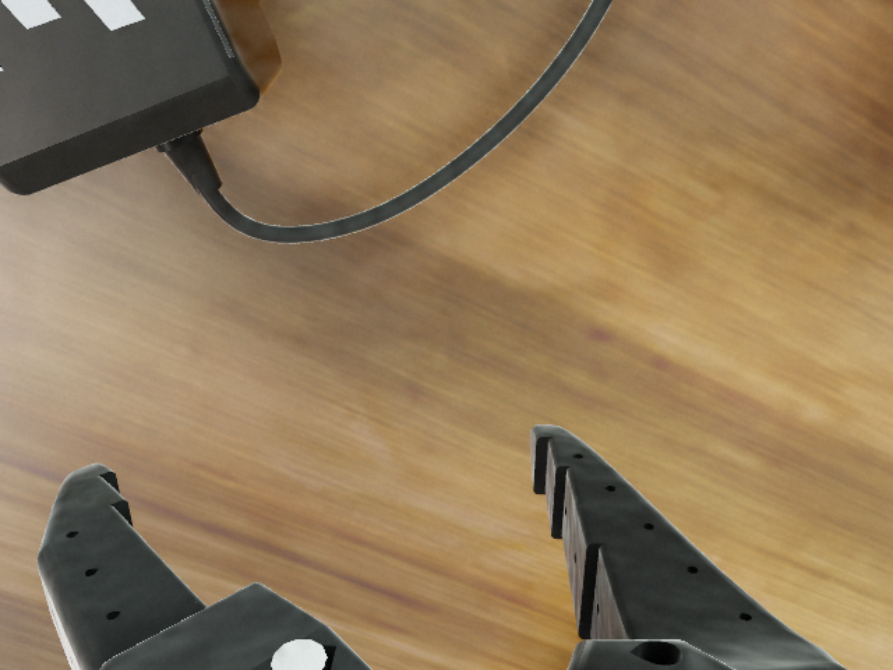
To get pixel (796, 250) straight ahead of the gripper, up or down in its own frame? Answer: up
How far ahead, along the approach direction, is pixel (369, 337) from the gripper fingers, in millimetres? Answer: 54
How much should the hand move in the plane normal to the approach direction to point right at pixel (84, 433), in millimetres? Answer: left: 90, down: 34
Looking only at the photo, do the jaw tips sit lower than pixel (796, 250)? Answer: yes
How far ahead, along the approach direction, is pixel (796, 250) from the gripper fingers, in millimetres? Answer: 57
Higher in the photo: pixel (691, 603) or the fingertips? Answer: the fingertips
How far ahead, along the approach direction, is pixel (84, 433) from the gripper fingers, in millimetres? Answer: 52
